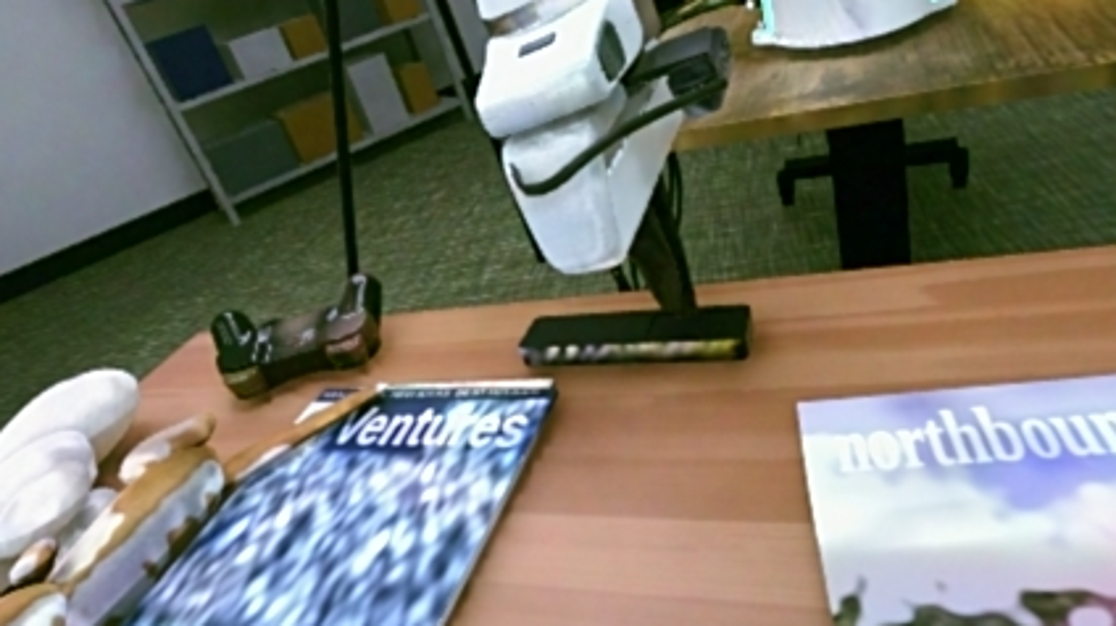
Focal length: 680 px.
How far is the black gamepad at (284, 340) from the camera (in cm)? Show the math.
True size ~ 14.1 cm
Endpoints: (216, 360), (381, 314)
Size in the image = sqrt((381 - 216)**2 + (360 - 314)**2) = 171 px
Distance = focal length * true size / size in the image = 680 * 14.1 / 171 = 56.1 cm
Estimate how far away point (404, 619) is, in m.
0.332
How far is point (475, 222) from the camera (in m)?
2.142
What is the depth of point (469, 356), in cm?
54.9
